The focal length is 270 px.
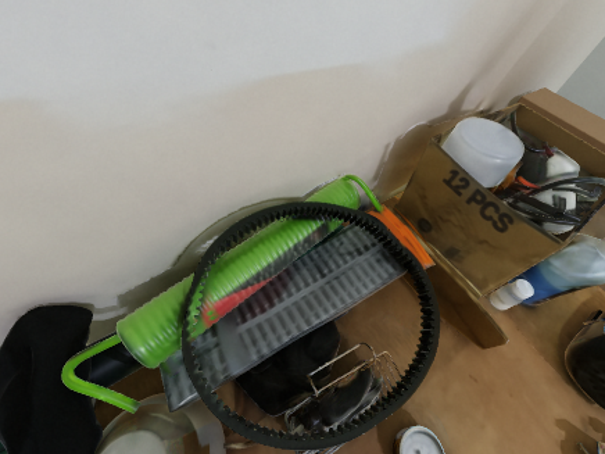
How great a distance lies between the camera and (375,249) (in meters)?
0.371

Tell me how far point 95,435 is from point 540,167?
0.651 metres

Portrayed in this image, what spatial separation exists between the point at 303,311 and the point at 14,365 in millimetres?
265

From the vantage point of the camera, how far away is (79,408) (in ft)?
0.807

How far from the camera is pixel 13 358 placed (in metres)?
0.257

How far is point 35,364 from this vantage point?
0.250 metres

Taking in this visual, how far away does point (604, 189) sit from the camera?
15.81 inches

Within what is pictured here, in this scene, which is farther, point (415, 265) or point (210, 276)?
point (415, 265)

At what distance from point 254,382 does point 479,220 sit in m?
0.365

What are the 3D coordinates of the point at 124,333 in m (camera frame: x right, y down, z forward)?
(-0.158, 0.096, 0.254)

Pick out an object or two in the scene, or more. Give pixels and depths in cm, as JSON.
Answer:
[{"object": "white plastic container", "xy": [494, 160], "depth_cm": 32.2}, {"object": "cardboard box", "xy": [466, 242], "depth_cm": 37.8}, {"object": "black drive belt", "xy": [376, 227], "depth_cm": 34.9}]

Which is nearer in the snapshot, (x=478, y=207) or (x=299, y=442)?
(x=299, y=442)

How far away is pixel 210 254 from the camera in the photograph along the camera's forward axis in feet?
0.909

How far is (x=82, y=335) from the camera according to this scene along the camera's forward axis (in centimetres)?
27.8

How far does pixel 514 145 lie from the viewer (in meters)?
0.332

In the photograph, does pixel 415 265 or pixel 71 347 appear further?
pixel 415 265

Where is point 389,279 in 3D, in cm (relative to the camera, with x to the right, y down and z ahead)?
(11.6, 7.0, 34.8)

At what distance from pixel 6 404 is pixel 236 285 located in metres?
0.192
